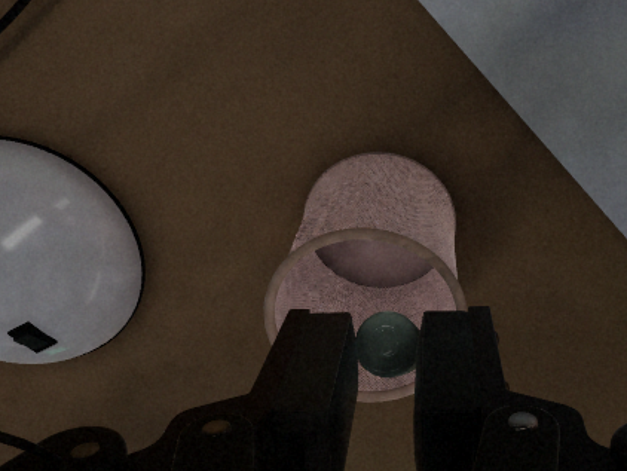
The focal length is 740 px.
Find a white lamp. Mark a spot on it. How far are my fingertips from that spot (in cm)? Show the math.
Where the fingertips would meet: pixel (389, 349), depth ≈ 17.6 cm
White lamp: pixel (12, 199), depth ≈ 37.9 cm
Ahead = object depth - fingertip depth = 37.9 - 17.6 = 20.3 cm
Right of the fingertips ≈ -19.8 cm
Down from the fingertips ≈ -3.3 cm
Straight-line distance = √(ahead² + right² + down²) = √(20.3² + (-19.8)² + (-3.3)²) = 28.5 cm
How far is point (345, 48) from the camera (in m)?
0.371
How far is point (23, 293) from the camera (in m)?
0.389
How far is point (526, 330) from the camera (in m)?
0.437
